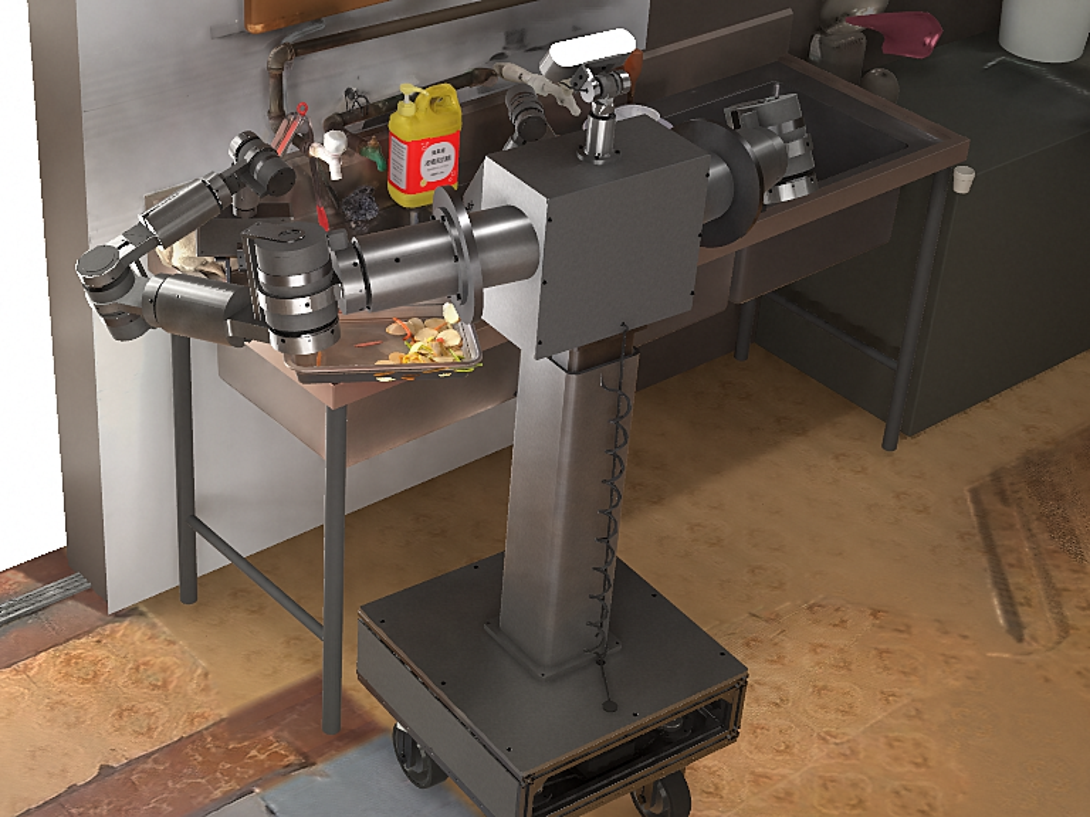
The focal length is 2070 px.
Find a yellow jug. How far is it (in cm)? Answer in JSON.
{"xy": [412, 162], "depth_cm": 418.4}
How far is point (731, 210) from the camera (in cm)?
345.5
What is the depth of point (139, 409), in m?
4.200
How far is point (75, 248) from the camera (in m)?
4.000
